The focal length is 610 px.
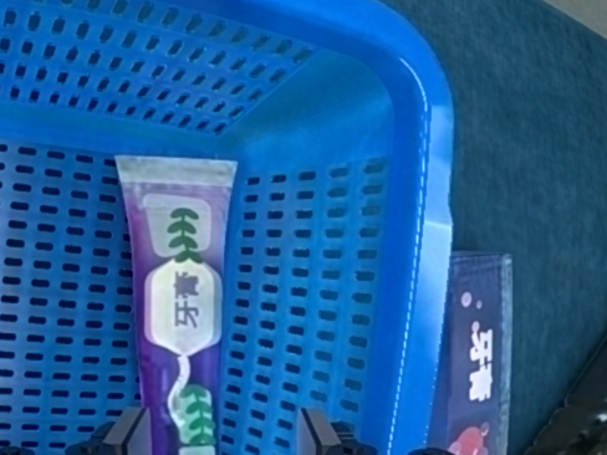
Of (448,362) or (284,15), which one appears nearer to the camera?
(284,15)

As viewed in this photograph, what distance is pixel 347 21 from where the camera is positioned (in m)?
0.180

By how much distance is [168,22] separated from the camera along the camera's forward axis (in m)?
0.260

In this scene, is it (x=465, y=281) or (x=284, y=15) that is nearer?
(x=284, y=15)

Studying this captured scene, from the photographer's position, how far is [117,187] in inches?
9.54

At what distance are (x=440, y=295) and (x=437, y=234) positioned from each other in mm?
20

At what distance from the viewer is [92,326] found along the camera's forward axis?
0.239 meters

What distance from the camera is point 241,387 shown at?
0.246 meters

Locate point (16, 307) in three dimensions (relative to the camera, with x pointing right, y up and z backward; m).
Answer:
(-0.113, -0.030, -0.219)

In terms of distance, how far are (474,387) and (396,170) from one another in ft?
0.507

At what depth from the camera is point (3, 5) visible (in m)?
0.158

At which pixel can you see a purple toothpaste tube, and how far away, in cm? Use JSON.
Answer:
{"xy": [185, 425], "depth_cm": 22.5}

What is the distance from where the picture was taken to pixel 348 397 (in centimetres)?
20.2

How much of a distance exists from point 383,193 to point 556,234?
247mm

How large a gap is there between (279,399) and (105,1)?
0.516ft

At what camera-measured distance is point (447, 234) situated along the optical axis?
0.645 ft

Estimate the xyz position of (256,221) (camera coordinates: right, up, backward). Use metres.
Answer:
(-0.019, 0.002, -0.251)

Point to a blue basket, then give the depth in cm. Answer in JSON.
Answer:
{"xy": [330, 116], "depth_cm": 22.2}
